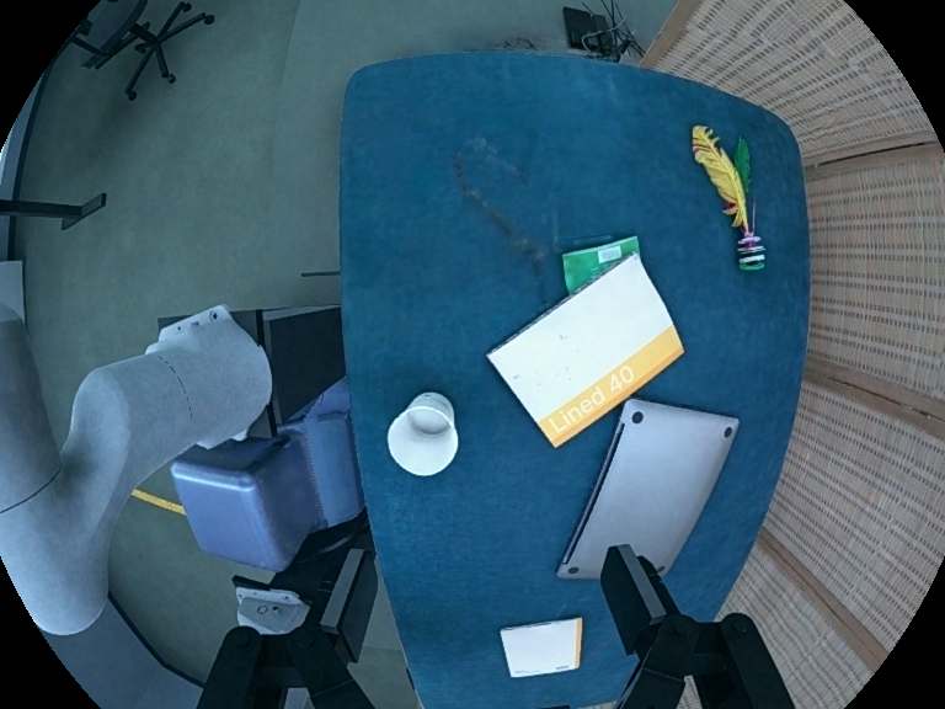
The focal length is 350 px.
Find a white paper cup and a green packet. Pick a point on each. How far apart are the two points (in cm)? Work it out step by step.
White paper cup: pixel (423, 453), depth ~ 37.7 cm
Green packet: pixel (596, 259), depth ~ 37.1 cm
Gap in the image plane ~ 28.9 cm
Depth gap = 37.7 - 37.1 = 0.6 cm
Distance = sqrt(gap in the image plane**2 + depth gap**2) = sqrt(28.9**2 + 0.6**2) = 28.9 cm
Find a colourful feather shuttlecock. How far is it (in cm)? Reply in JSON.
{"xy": [725, 175], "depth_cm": 34.4}
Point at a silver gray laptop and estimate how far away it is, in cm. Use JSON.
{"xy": [652, 476], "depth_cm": 42.0}
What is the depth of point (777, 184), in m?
0.351
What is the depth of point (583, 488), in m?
0.439
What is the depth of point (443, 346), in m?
0.403
